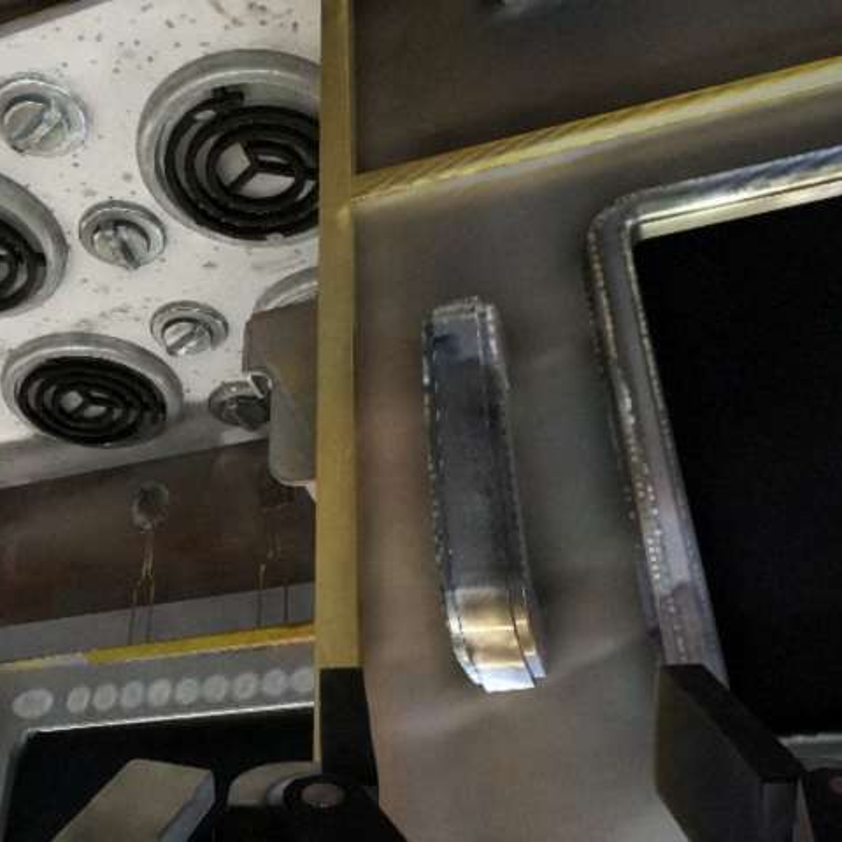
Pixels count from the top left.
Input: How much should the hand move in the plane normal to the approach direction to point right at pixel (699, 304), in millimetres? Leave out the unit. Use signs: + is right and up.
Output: 77, 57
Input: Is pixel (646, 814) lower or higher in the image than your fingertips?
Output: lower
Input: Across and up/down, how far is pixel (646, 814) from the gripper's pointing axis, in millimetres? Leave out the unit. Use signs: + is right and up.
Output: 42, -49
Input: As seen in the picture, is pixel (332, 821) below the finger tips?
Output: yes
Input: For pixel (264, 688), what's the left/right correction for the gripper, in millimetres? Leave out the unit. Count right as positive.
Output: -54
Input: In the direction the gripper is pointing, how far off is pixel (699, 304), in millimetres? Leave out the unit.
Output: 131
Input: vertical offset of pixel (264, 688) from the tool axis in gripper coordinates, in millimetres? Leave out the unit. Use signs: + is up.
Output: -149
